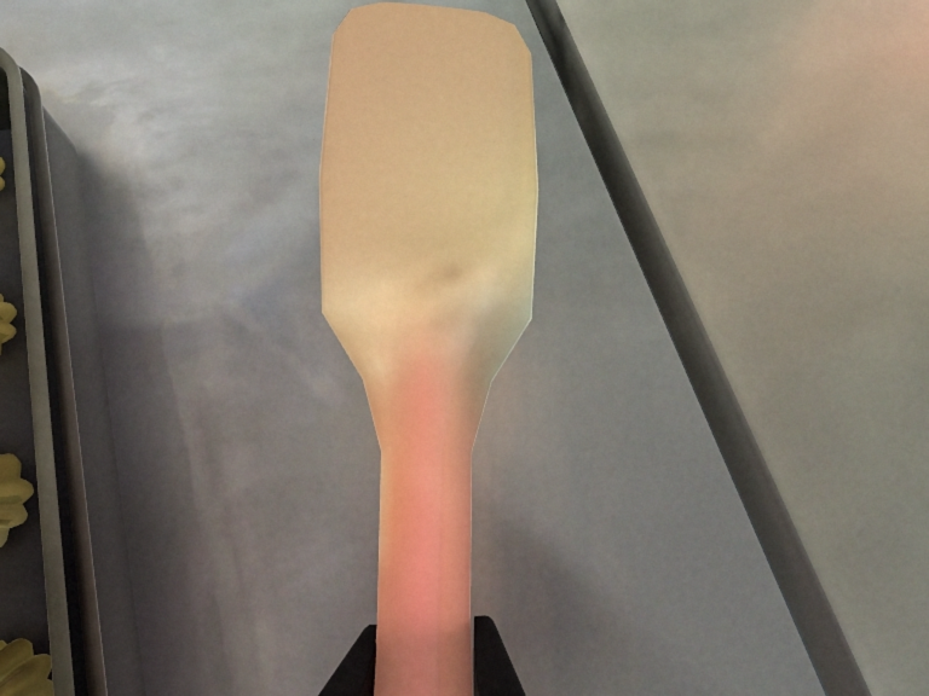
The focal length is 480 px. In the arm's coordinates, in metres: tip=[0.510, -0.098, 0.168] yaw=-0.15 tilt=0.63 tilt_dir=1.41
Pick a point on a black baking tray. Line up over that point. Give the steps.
Black baking tray: pixel (92, 550)
Spot straight below the gripper: (442, 581)
Offset right in the image ~ -0.104 m
Offset up in the image ~ 0.013 m
Image right, in the arm's axes = (cos(yaw), sin(yaw)) = (cos(-0.15), sin(-0.15)) = (0.989, -0.149)
Image up, in the arm's axes = (-sin(yaw), cos(yaw)) = (0.149, 0.989)
Move = offset right * image right + offset up * image up = -0.104 * (0.989, -0.149) + 0.013 * (0.149, 0.989) = (-0.101, 0.028) m
Target = tip + move = (0.510, -0.098) + (-0.101, 0.028) = (0.409, -0.070) m
Distance to move = sqrt((-0.101)**2 + 0.028**2) = 0.105 m
Lined up already (within 0.02 m)? 0.105 >= 0.02, so no
